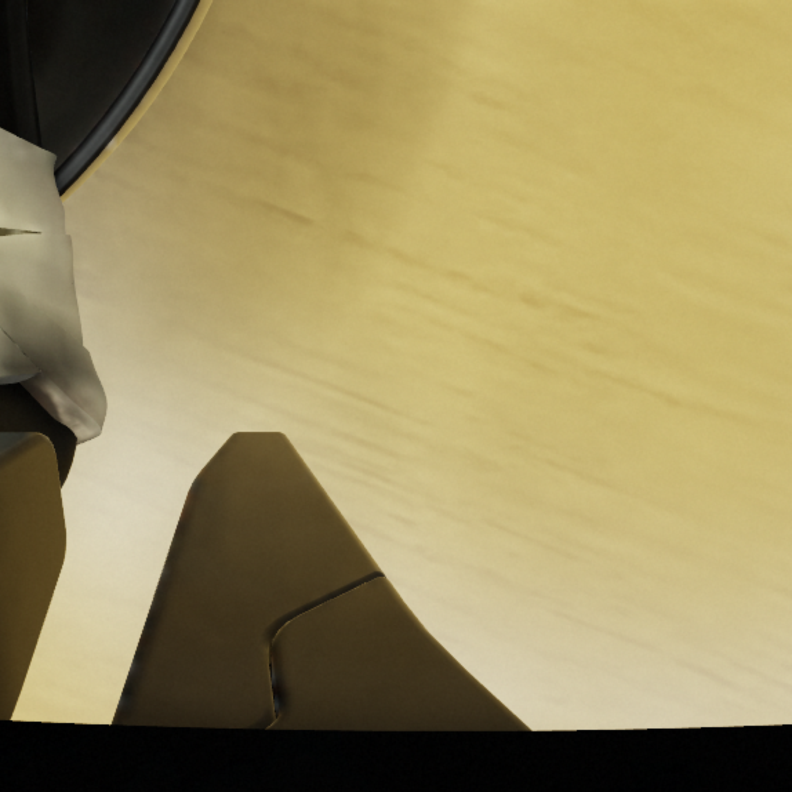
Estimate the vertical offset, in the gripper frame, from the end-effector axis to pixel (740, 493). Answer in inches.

Go 2.2 in down.

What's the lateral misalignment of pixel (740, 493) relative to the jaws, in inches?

Maybe 3.1 in right.

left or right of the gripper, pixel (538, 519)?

I'd say right.

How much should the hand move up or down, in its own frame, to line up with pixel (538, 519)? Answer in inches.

It's 2.3 in down.

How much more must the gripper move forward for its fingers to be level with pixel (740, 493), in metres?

Close to 0.115 m.

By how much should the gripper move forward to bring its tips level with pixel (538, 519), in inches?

4.4 in from the fingertips.

